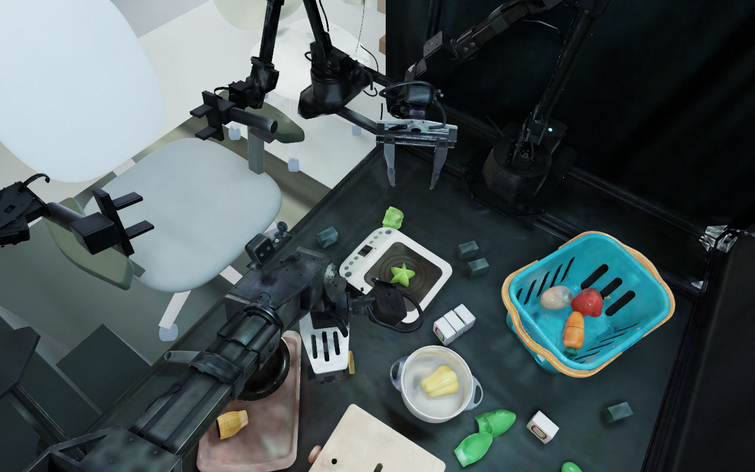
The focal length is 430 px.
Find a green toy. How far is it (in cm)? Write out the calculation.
Pixel: (472, 452)
Edge pixels: (457, 458), (491, 435)
Size in the image = sqrt((491 - 457)**2 + (458 - 435)**2) = 41 px
Real size ~ 6.5 cm
Depth = focal length * real size / size in the image = 430 * 6.5 / 41 = 68.2 cm
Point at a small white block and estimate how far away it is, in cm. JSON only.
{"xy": [540, 430], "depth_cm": 66.6}
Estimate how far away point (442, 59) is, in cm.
76.1
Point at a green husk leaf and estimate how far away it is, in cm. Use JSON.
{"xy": [507, 419], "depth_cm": 68.5}
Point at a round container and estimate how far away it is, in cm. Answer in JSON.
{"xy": [425, 356], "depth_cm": 73.1}
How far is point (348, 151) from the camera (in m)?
2.082
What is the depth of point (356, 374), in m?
0.731
